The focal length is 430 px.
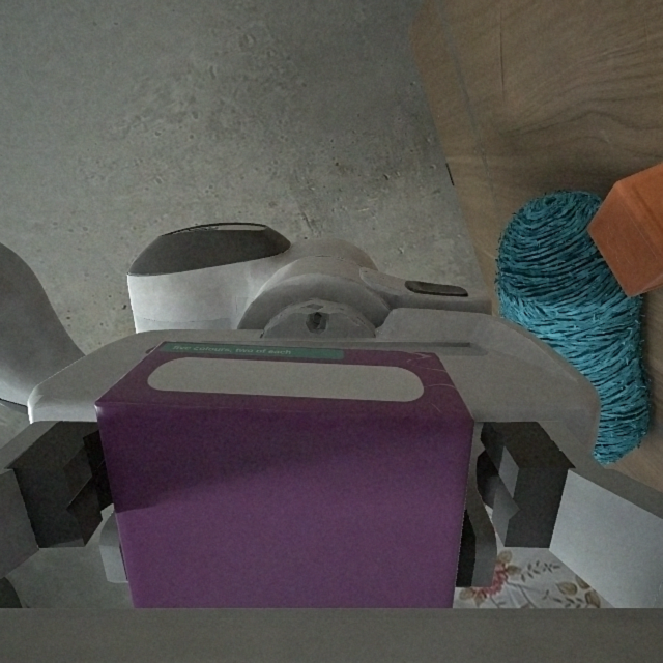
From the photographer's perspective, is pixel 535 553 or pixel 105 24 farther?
pixel 105 24

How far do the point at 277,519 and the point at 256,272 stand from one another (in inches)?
7.73

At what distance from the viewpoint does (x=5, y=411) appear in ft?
3.344

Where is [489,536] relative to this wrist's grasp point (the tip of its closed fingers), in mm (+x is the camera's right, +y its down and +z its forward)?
(44, 23, 7)

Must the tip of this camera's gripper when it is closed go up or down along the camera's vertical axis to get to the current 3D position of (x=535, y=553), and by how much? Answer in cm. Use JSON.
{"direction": "down", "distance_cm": 32.1}

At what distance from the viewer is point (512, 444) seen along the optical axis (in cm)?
7.8

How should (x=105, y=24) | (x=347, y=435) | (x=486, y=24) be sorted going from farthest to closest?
(x=105, y=24)
(x=486, y=24)
(x=347, y=435)

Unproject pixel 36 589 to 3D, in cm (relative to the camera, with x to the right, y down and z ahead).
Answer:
(-85.7, 75.2, 123.8)

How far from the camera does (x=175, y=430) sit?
78 millimetres

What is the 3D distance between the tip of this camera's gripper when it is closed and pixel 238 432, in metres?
0.018

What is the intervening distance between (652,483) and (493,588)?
0.302m

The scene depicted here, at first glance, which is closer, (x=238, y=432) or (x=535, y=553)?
(x=238, y=432)

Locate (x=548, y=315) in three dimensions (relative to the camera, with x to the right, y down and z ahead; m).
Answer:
(0.175, -0.013, 0.343)

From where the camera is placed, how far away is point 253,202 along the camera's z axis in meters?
0.834

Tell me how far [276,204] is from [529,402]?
0.767m

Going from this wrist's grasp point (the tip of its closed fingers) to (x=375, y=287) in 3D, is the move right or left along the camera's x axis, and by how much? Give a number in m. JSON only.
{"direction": "right", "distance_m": 0.028}

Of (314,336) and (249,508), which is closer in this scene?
(249,508)

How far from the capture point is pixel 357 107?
770 millimetres

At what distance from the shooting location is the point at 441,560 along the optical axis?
3.43 inches

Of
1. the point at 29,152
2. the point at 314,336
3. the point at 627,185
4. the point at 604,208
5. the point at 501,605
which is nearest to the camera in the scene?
the point at 314,336

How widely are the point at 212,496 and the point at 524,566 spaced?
731 mm

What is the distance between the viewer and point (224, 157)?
31.61 inches

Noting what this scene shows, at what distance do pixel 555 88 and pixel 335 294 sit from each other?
0.301m

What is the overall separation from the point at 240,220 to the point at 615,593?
2.797 feet

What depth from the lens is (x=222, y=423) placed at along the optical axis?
0.078 metres

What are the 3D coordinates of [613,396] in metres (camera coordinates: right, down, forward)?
(0.247, 0.057, 0.372)

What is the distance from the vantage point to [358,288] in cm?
20.2
